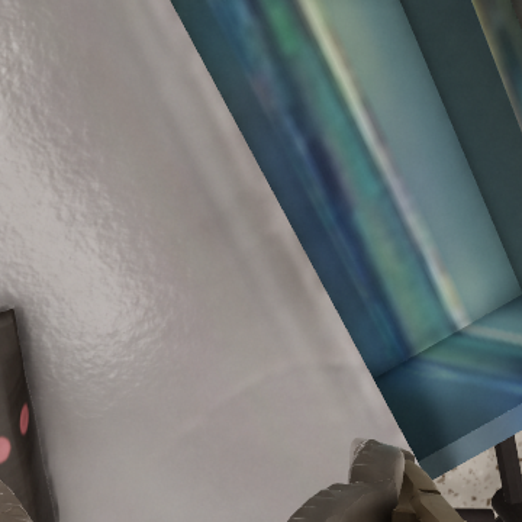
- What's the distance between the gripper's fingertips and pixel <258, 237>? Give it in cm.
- I estimate 7.9 cm.
